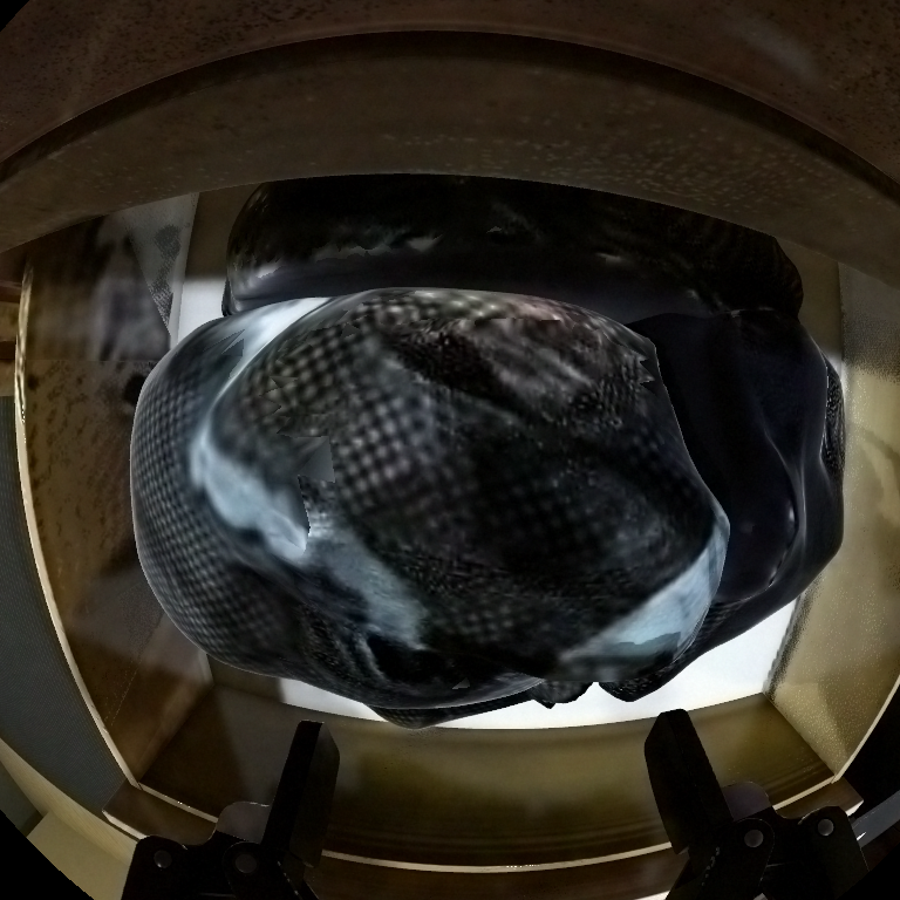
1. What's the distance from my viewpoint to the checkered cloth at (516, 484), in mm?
Approximately 113 mm.
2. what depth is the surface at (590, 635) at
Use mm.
Approximately 110 mm.
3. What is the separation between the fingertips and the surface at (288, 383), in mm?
Approximately 117 mm.
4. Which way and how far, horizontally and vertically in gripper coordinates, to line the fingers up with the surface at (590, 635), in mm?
Right: 29 mm and up: 14 mm.
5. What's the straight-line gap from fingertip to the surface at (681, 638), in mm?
Approximately 67 mm.
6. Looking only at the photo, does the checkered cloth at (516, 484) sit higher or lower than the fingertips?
Higher.
